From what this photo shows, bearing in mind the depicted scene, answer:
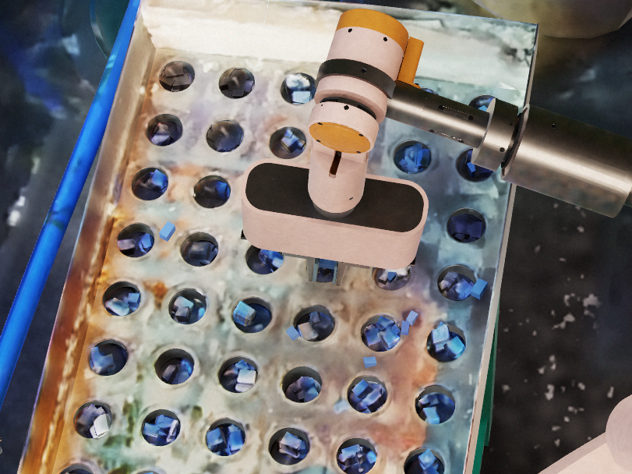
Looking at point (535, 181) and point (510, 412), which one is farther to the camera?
point (510, 412)

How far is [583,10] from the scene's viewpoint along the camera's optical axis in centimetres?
267.1

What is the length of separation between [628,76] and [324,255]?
1231 mm

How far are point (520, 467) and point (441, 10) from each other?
676mm

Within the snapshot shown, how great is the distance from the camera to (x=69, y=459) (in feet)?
5.715

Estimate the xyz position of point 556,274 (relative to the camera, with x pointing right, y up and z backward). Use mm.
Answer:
(313, -48, -2704)

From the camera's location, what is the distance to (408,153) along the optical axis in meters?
1.844

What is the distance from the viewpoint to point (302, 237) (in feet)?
5.448

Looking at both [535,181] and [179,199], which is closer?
[535,181]

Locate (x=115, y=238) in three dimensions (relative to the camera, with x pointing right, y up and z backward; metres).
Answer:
(-0.177, -0.002, -1.832)

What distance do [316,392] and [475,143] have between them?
0.338 metres

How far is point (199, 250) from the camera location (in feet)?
5.980

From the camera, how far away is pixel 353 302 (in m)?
1.786

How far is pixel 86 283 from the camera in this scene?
70.82 inches

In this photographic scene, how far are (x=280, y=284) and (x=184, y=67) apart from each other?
24.9cm

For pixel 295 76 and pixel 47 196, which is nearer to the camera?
pixel 295 76

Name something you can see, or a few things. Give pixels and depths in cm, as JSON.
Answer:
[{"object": "blue pipe", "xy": [21, 317], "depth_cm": 186.5}]

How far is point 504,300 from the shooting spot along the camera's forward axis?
2.691m
